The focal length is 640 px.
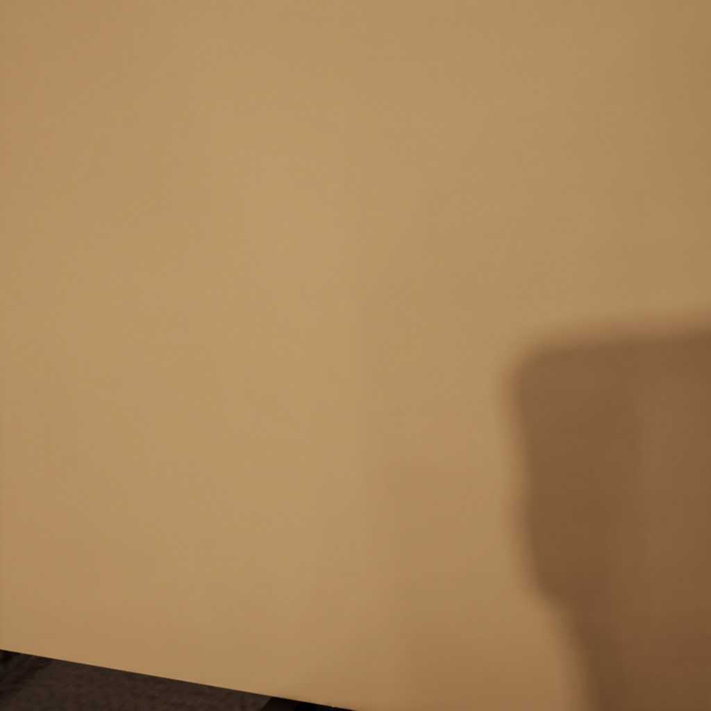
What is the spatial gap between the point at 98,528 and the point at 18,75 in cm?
8.9

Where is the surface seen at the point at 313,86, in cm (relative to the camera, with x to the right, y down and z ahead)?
(-0.7, -4.3, 10.2)

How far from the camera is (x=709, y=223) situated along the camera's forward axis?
92 millimetres

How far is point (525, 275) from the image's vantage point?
0.328 feet

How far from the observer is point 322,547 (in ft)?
0.395

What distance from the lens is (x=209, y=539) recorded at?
5.00 inches

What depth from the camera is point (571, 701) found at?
11.4 cm

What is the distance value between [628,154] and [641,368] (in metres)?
0.032

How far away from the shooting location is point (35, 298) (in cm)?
12.5

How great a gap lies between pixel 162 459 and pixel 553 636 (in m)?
0.080

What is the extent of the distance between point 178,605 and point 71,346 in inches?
2.27

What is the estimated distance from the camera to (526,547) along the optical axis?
110mm

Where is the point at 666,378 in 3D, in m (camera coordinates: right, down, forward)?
(0.048, 0.003, 0.098)

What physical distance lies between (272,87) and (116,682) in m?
0.196

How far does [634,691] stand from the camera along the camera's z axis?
110 millimetres

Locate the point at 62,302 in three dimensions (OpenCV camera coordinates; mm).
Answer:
(-57, -10, 124)

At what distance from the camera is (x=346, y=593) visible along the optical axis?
0.121 meters

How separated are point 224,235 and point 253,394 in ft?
0.096
